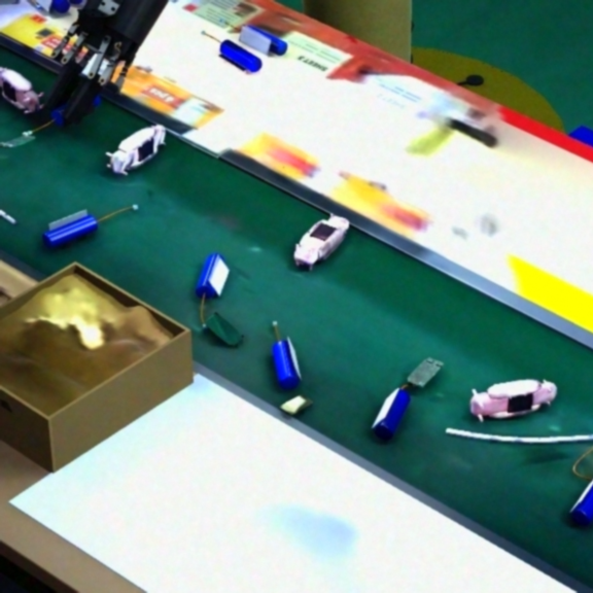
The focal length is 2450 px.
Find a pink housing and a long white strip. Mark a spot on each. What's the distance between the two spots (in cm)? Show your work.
Pink housing: pixel (506, 400), depth ≈ 259.0 cm
Long white strip: pixel (483, 438), depth ≈ 257.2 cm
Offset across the image ≈ 4.5 cm
Depth offset = 259.0 - 257.2 = 1.8 cm
Distance = √(offset across the image² + depth offset²) = √(4.5² + 1.8²) = 4.8 cm
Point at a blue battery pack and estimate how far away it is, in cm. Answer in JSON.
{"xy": [67, 227], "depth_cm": 283.9}
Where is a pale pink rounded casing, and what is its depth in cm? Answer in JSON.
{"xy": [16, 82], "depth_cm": 306.1}
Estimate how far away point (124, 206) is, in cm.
290.8
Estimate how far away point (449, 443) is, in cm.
257.0
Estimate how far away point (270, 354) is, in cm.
268.6
